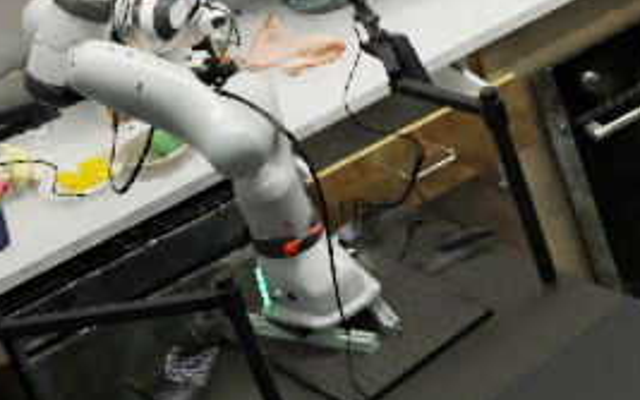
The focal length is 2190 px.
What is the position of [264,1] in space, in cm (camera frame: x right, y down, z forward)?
(-12.0, -43.1, 472.6)

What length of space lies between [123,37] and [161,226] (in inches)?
14.48

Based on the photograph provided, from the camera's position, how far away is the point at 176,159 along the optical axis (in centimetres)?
417.8

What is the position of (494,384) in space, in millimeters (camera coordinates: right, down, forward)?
(277, 292, 3467)

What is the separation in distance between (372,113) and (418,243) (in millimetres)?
611

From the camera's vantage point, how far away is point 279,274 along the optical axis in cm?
368.5

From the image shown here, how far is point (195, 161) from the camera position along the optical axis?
4164 millimetres

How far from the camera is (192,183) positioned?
410.4 cm

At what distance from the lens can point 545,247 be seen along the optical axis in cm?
360.1

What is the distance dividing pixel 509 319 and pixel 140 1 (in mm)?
941

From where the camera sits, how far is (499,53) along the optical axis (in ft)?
14.07

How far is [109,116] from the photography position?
4.40 meters

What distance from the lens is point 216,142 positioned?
3520mm

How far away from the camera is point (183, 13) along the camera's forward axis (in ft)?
13.22

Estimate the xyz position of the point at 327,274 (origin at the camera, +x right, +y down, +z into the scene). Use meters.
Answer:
(0.012, 0.124, 3.655)
